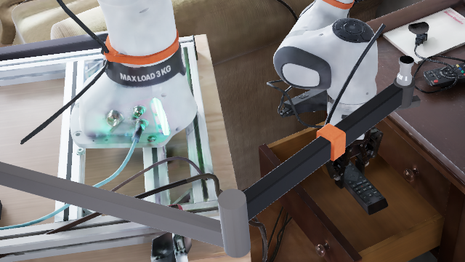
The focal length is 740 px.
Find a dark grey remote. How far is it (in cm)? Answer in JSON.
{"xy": [362, 196], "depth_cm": 141.4}
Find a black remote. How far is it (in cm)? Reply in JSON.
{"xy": [431, 76], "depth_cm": 149.1}
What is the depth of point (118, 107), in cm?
123.9
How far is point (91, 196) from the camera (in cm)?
75.3
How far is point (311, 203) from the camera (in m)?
1.474
